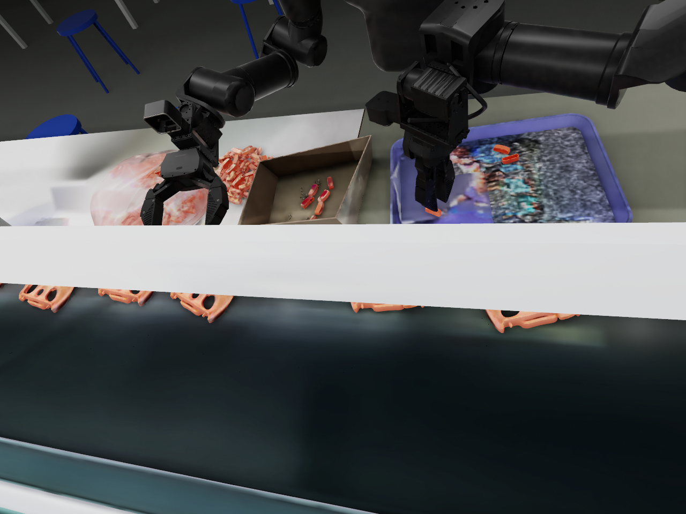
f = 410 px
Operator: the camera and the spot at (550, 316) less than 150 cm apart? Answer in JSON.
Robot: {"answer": true}
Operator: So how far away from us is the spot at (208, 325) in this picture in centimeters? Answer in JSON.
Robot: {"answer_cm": 79.1}
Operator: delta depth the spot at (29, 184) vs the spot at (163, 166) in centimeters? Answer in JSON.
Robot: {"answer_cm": 48.2}
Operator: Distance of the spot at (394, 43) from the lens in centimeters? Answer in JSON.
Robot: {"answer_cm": 77.2}
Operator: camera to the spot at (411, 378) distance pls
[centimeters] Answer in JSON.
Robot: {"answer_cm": 64.4}
